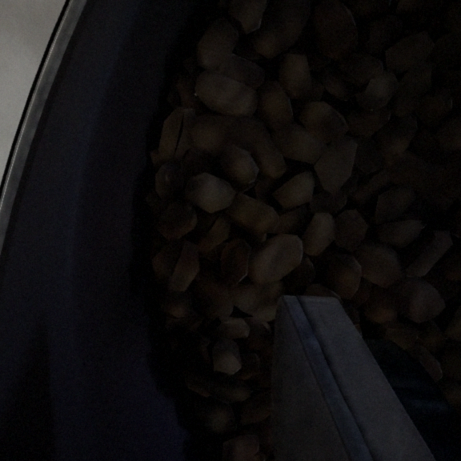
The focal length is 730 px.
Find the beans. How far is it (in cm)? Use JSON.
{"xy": [315, 172], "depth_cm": 15.7}
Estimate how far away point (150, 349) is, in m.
0.171
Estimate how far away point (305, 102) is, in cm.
15.5
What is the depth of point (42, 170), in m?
0.070
